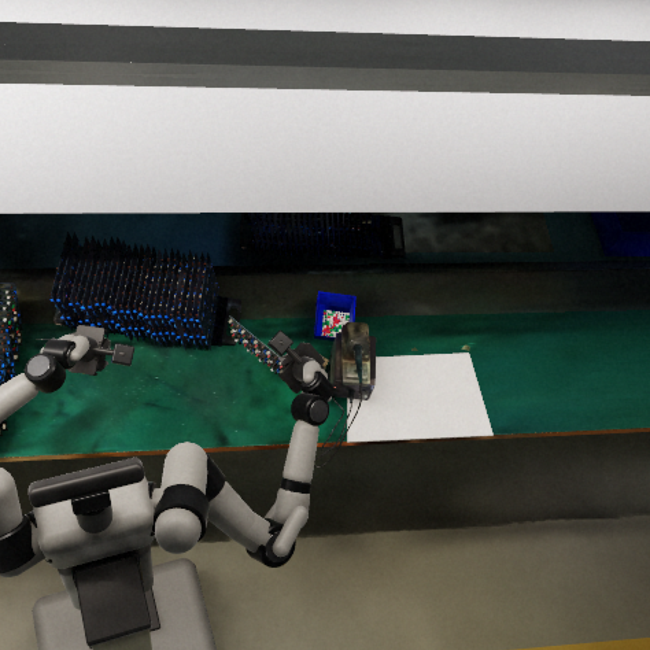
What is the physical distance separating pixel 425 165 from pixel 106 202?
2.161 feet

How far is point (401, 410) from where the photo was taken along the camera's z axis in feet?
7.570

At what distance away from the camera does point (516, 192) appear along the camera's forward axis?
6.170 ft

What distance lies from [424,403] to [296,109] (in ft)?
3.323

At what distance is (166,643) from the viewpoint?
2.423 metres

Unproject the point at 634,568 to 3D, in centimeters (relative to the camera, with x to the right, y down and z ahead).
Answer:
(103.9, 81.8, 294.3)

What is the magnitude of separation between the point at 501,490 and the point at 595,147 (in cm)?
155.5

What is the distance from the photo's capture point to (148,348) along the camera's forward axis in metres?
2.293

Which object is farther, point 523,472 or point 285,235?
point 523,472

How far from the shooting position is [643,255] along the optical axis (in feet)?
8.876

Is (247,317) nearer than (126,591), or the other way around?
(126,591)

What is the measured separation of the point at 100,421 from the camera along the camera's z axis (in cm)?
216.8

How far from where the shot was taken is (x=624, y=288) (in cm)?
263.2

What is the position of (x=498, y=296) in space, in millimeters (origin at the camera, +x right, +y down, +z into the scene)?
(510, -83, 2549)

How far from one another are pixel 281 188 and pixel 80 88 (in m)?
0.466

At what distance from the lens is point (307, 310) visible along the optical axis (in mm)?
2429

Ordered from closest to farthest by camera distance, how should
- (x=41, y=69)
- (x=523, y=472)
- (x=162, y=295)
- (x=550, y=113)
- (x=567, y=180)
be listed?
(x=41, y=69), (x=550, y=113), (x=567, y=180), (x=162, y=295), (x=523, y=472)
